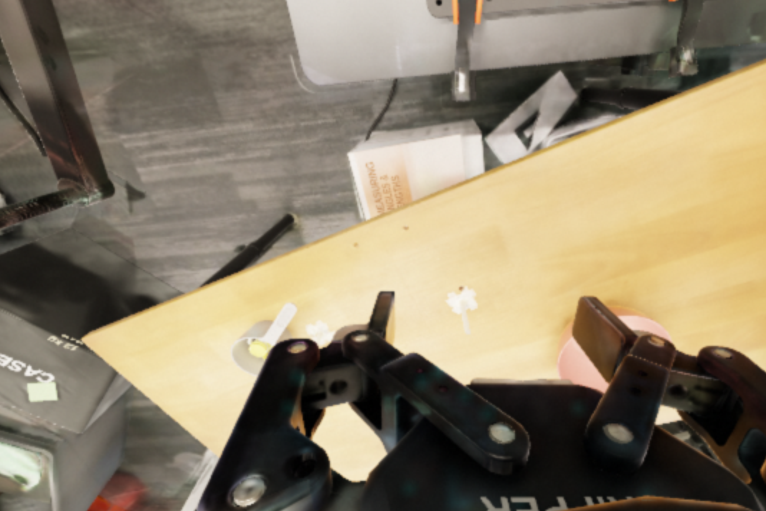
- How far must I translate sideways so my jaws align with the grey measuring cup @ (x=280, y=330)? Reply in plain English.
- About 25.1 centimeters left.
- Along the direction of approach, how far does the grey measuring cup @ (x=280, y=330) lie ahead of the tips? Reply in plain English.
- About 31.1 centimeters, forward only.
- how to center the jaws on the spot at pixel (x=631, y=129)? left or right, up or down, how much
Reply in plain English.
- It needs 22.9 centimeters right and 7.6 centimeters up.
